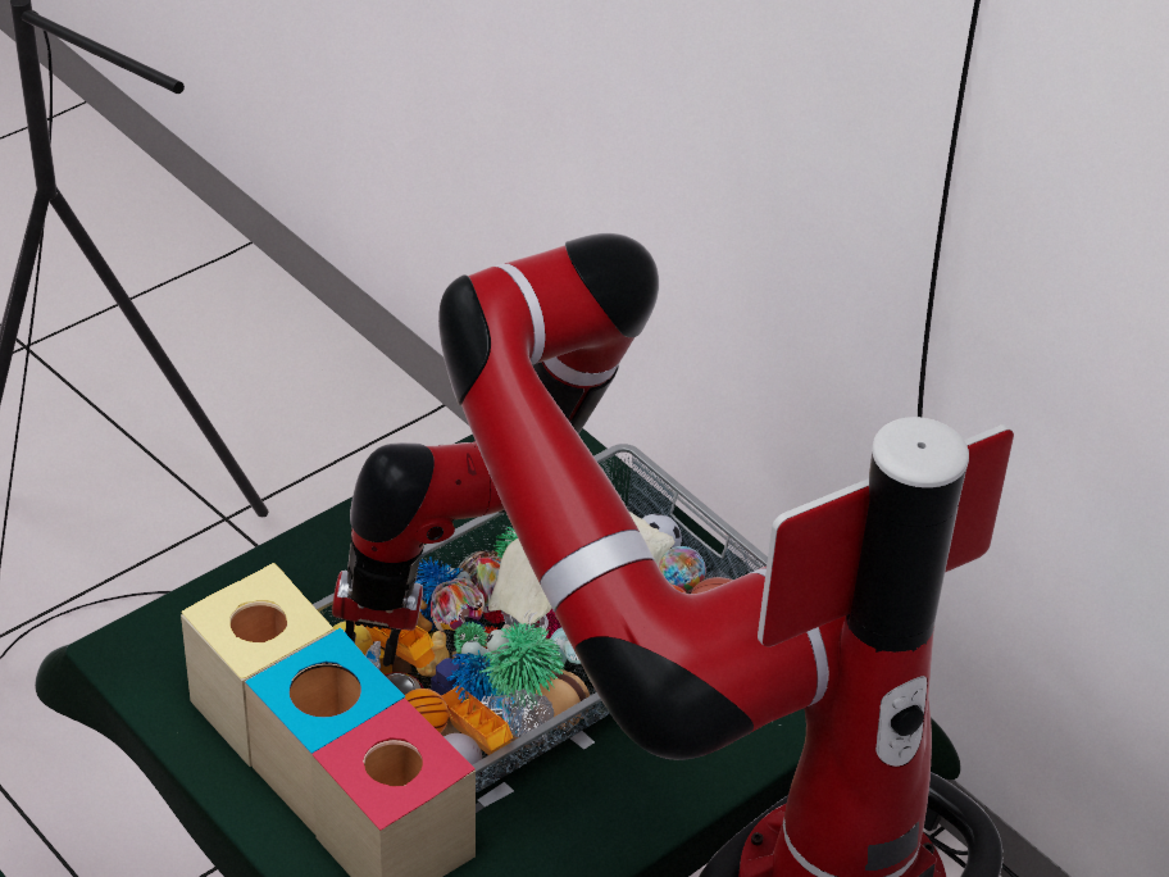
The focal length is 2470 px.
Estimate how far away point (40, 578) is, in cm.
411.6
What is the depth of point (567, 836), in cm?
279.0
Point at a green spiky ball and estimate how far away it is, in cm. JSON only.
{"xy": [528, 654], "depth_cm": 286.4}
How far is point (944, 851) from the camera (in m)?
3.700
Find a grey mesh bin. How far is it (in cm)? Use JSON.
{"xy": [691, 498], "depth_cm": 310.3}
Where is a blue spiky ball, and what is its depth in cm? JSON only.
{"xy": [472, 653], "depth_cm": 290.1}
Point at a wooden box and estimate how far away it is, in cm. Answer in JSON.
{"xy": [281, 722], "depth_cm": 272.7}
